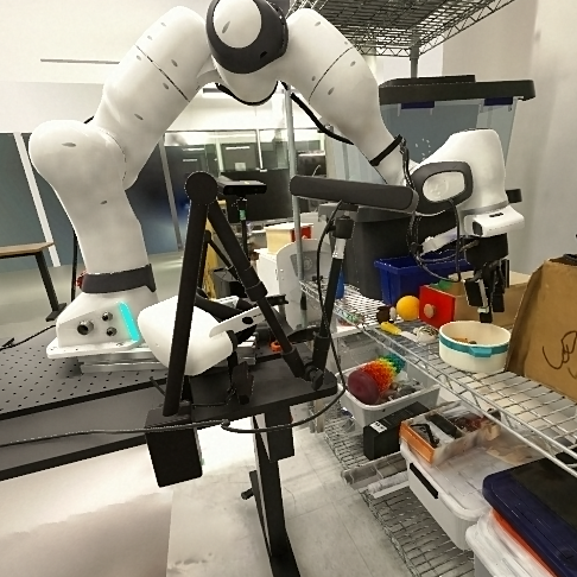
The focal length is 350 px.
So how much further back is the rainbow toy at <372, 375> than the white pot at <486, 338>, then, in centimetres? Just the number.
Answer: 62.5
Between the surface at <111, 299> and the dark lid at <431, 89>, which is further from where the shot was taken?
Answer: dark lid at <431, 89>
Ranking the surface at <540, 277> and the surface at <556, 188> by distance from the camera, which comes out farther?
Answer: surface at <556, 188>
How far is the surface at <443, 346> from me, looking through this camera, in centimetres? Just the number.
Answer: 66.0
